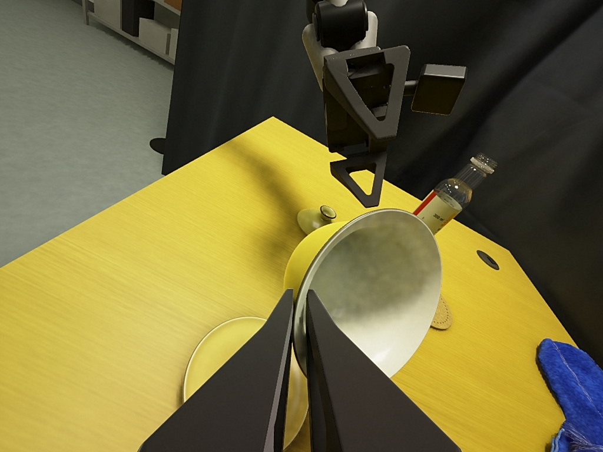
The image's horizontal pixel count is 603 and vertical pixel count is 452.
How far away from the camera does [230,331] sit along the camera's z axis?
20.5 cm

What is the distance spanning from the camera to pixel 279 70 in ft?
3.249

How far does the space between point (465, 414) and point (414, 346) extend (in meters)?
0.222

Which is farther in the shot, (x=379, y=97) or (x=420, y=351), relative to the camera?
(x=420, y=351)

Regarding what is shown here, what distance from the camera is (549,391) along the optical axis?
35.6 centimetres

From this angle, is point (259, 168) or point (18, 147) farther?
point (18, 147)

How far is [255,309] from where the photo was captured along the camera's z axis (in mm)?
248

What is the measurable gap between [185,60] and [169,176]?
1028 mm

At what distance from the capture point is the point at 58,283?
19.1 centimetres

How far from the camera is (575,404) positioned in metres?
0.334

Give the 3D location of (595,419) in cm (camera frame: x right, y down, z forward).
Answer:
(38.8, 25.6, 32.7)

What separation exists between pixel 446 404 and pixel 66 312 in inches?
14.18

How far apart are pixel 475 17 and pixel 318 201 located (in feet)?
2.961

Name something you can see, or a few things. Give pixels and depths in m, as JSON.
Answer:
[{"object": "clear bottle", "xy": [443, 204], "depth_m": 0.433}]

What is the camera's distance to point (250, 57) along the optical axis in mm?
1004

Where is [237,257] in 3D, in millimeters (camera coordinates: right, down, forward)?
(-74, 36, 284)

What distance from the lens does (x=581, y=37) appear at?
67.6 cm

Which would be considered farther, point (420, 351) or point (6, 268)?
point (420, 351)
